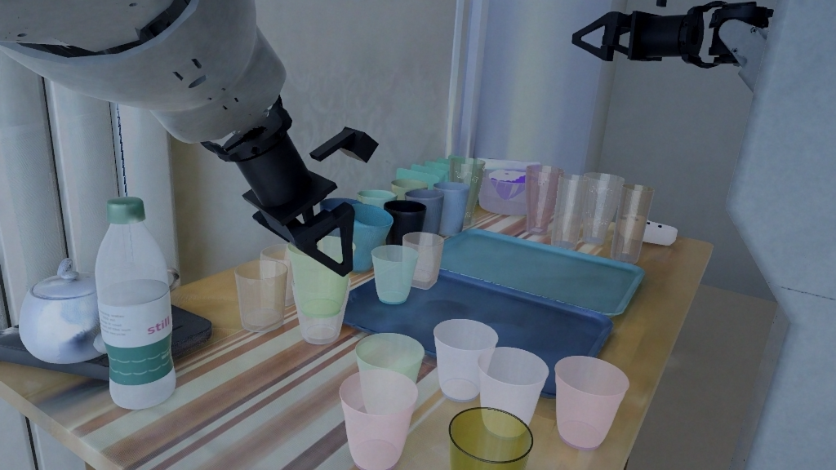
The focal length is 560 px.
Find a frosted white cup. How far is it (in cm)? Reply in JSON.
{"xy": [455, 383], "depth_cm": 62.5}
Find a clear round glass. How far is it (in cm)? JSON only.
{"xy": [269, 294], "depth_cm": 74.2}
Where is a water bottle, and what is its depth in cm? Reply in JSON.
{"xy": [138, 294], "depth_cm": 54.5}
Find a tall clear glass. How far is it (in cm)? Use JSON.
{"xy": [563, 228], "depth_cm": 114.9}
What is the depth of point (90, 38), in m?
0.18
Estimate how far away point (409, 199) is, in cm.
109.4
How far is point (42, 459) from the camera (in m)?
0.79
